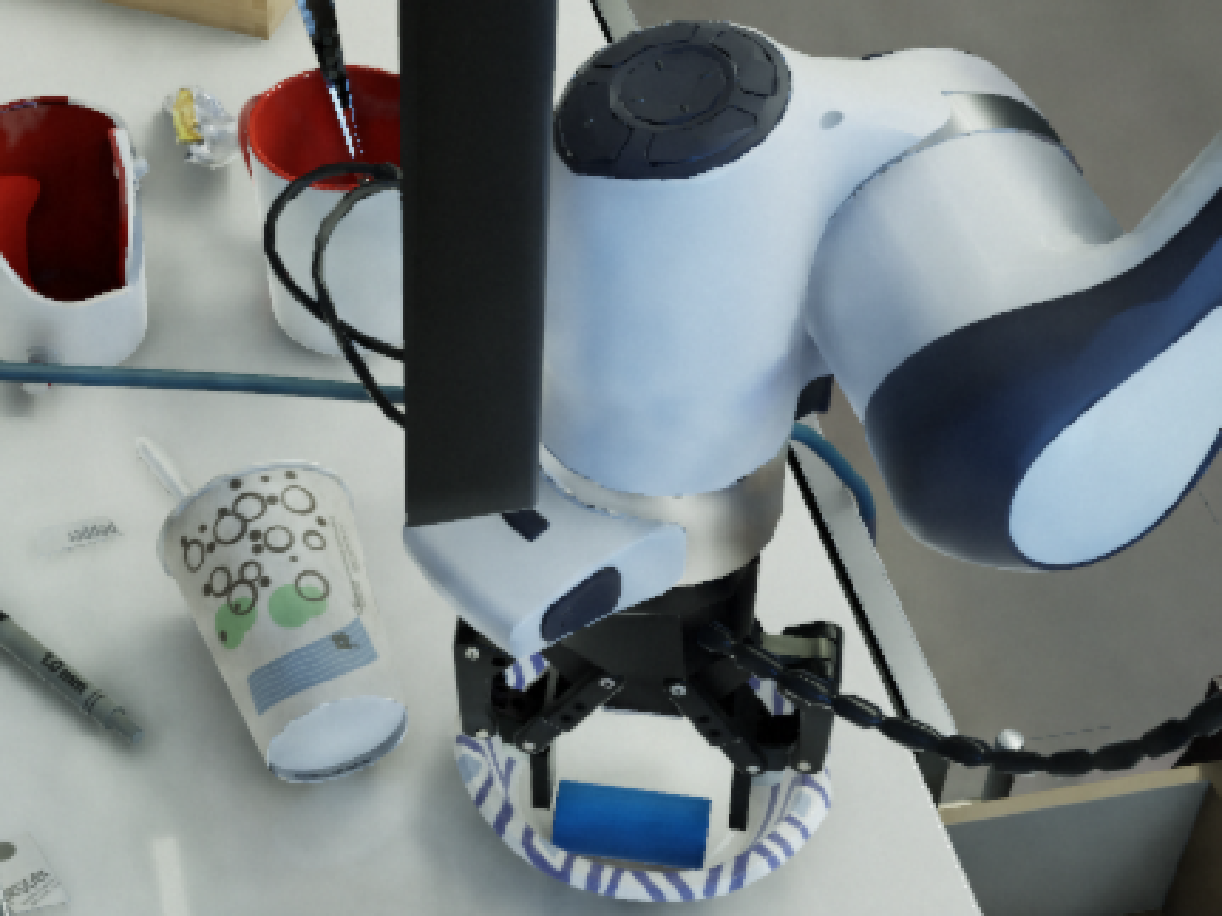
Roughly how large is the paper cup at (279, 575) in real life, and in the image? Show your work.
Real size ≈ 13.5 cm
Opposite edges: (227, 470), (373, 762)
Size in pixels = √((373 - 227)² + (762 - 470)²) = 326 px
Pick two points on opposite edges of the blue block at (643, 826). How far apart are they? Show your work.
Real size ≈ 6.1 cm
Opposite edges: (553, 814), (708, 835)
Size in pixels = √((708 - 553)² + (835 - 814)²) = 156 px
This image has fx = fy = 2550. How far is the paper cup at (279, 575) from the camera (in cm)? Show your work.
Distance from the camera = focal length × real size / size in pixels = 2550 × 13.5 / 326 = 105.6 cm
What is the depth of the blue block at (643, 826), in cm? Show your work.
Distance from the camera = focal length × real size / size in pixels = 2550 × 6.1 / 156 = 99.7 cm
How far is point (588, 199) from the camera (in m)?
0.74
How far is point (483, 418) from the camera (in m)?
0.33
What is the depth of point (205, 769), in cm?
106.2
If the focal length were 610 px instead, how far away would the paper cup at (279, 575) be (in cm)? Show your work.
Distance from the camera = focal length × real size / size in pixels = 610 × 13.5 / 326 = 25.3 cm
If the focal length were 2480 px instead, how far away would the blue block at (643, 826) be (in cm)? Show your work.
Distance from the camera = focal length × real size / size in pixels = 2480 × 6.1 / 156 = 97.0 cm
